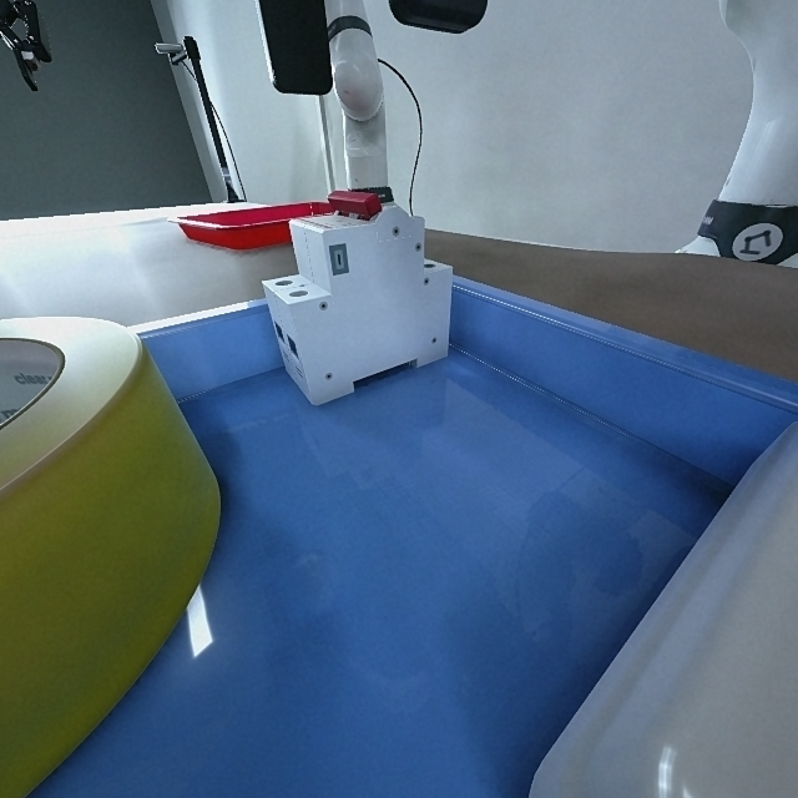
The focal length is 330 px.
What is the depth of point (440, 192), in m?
1.250
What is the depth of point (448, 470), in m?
0.112
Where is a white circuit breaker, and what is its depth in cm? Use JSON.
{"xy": [370, 276], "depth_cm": 12.9}
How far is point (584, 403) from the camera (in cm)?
13.1
